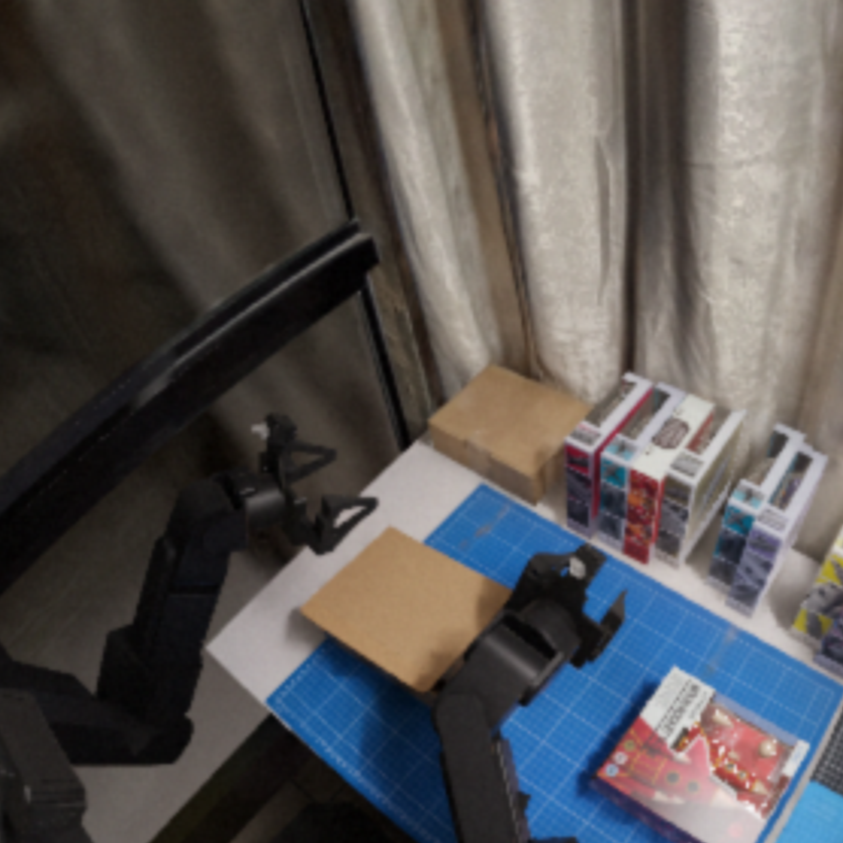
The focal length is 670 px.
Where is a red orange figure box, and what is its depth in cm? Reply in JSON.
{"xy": [665, 450], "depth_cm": 78.4}
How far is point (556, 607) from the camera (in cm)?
63.5
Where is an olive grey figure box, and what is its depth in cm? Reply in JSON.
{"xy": [683, 501], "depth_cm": 77.7}
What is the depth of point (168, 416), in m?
0.84
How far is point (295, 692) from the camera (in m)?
0.82
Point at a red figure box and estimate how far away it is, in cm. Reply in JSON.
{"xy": [683, 744], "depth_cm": 65.2}
